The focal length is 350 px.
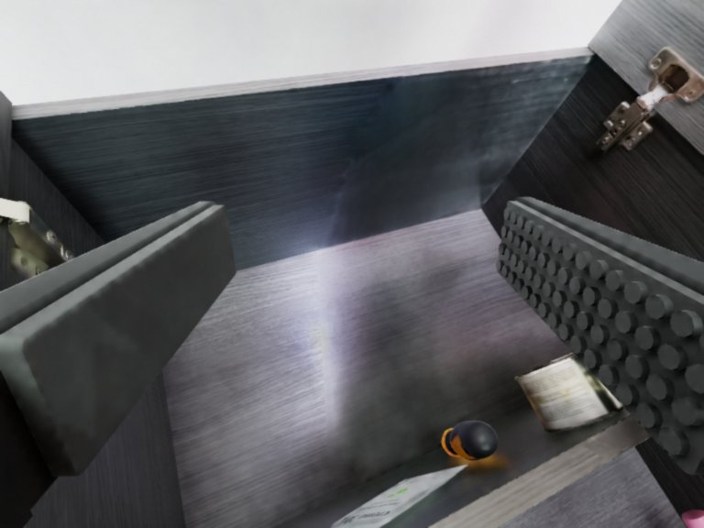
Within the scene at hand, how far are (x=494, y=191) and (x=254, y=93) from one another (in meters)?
0.465

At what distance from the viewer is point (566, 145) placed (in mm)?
472

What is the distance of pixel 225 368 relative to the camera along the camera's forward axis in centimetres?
46.2

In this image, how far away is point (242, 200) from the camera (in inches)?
15.62

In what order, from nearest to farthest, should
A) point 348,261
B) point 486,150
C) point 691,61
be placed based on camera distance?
point 691,61 < point 486,150 < point 348,261

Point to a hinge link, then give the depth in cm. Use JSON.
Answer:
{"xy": [16, 212], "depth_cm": 20.2}

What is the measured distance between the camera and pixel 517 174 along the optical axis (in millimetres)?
561

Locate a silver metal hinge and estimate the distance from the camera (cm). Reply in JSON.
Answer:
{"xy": [620, 128], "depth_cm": 39.1}

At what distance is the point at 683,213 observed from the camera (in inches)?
14.58

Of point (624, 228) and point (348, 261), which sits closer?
point (624, 228)

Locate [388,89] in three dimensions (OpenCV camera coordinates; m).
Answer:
(0.035, -0.167, 0.337)

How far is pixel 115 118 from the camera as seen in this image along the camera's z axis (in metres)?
0.265

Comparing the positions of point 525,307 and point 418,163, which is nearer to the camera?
point 418,163

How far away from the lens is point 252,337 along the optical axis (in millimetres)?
486

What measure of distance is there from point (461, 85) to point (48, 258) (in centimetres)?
39.0

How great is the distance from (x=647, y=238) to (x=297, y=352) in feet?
1.481

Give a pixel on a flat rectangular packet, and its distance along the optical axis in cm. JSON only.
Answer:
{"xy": [374, 512], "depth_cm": 24.9}

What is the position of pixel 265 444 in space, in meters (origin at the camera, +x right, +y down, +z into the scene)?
(-0.105, 0.219, 0.428)

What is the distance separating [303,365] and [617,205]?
0.445 m

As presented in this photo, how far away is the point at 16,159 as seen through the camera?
0.249m
